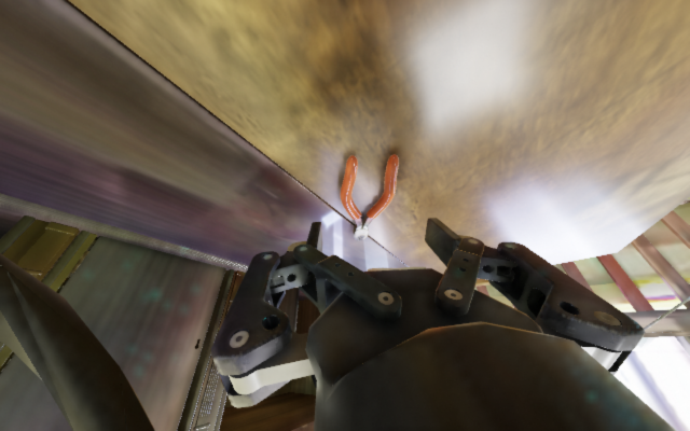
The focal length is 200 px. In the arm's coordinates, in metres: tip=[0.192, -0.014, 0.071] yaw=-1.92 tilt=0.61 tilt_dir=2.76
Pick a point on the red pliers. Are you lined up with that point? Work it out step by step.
Red pliers: at (348, 186)
Going straight down, the gripper lands at: (368, 195)
Offset right in the picture: about -0.020 m
Offset up in the picture: about 0.025 m
Picture right, in the arm's axes = (cos(yaw), sin(yaw)) = (cos(-1.92), sin(-1.92)) = (-0.342, -0.940)
Picture up, in the arm's axes = (-sin(yaw), cos(yaw)) = (0.940, -0.342)
Move = offset right * picture right + offset up * picture up = -0.020 * (-0.342, -0.940) + 0.025 * (0.940, -0.342) = (0.030, 0.010) m
Target = tip + move = (0.192, -0.014) + (0.030, 0.010) = (0.222, -0.004) m
Length of the move = sqrt(0.030^2 + 0.010^2) = 0.032 m
Lined up (within 0.02 m)? 0.032 >= 0.02, so no
